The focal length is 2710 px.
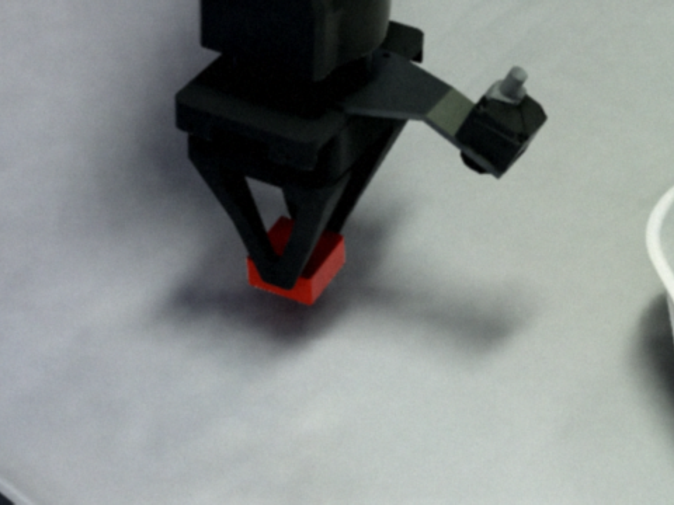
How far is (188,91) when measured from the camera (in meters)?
1.091

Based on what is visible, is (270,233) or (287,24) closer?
(287,24)

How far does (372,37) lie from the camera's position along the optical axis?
1077 mm

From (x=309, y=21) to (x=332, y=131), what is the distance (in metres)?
0.051

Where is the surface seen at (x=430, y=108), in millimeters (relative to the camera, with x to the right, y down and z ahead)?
(37, -57, 1080)

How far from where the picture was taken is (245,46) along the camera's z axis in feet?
3.510

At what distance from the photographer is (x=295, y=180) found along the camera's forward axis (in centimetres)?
109.2

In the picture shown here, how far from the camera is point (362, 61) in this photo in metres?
1.093

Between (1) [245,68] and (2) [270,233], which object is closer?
(1) [245,68]

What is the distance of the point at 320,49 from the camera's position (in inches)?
41.51

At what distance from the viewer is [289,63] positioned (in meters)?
1.063

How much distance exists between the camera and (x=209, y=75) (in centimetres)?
110.2

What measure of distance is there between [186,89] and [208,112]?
2.0 centimetres

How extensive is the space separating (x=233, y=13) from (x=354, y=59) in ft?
0.181

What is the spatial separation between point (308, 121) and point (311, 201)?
0.122 feet

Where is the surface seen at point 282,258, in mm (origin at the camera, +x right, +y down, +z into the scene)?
(-23, 3, 1140)

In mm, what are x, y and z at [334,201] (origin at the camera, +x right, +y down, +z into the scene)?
(-1, -21, 1108)

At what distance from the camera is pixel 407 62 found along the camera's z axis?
1.108 metres

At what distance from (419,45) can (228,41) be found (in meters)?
0.096
